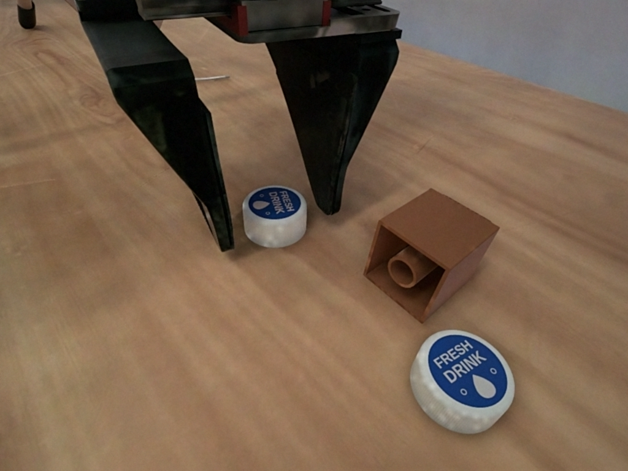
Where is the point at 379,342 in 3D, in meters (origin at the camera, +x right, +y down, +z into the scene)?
(0.024, 0.040, 0.136)

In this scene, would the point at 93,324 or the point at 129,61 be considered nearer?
the point at 129,61

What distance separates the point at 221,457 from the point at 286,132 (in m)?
0.202

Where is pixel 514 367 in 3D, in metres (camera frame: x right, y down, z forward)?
(0.073, 0.048, 0.132)

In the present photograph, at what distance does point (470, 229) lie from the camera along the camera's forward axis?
5.40 inches

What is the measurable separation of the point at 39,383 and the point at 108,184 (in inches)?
4.47

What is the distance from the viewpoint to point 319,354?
0.432 feet

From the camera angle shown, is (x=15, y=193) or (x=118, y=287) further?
(x=15, y=193)

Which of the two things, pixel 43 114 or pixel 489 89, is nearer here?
pixel 43 114

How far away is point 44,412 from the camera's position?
0.113 meters

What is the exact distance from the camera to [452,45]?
433mm

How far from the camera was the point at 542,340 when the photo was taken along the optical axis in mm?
141

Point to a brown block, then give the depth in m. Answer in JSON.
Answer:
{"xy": [424, 273], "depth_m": 0.139}

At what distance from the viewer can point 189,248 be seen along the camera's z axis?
16.7cm

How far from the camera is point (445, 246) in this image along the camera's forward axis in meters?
0.129

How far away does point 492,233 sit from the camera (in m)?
0.136

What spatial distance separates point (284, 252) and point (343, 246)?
0.091ft

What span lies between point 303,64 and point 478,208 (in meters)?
0.120
